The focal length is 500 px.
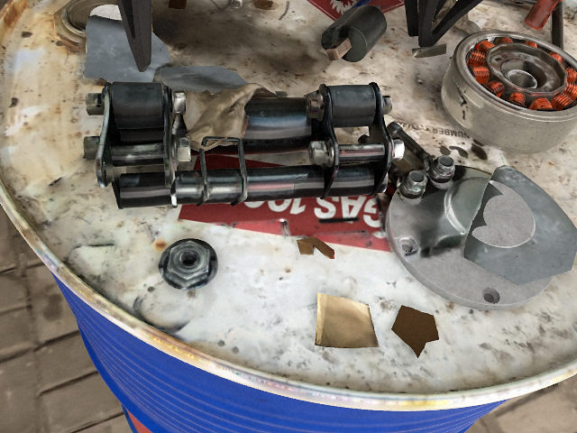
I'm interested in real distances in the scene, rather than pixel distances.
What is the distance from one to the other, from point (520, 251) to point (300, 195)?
0.153 m

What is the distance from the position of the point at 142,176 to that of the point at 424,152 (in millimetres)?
203

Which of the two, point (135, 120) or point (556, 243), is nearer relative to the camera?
point (135, 120)

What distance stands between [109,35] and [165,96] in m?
0.163

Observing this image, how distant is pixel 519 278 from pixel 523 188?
0.081 meters

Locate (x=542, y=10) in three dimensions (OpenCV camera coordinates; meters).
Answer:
(0.259, -0.210, 0.509)

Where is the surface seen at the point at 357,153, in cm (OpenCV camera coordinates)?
(4.4, -4.0, 31.5)

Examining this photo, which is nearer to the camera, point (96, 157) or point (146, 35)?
point (146, 35)

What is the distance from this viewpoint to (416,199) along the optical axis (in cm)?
35.6

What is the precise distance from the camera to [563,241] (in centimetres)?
34.7

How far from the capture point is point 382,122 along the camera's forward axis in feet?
1.056

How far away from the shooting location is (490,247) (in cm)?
33.5

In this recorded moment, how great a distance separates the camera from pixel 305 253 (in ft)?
1.068

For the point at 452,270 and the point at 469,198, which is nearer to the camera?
the point at 452,270

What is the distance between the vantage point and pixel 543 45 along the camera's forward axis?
0.431m

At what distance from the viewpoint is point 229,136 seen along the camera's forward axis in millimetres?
327

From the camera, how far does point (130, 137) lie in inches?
13.08
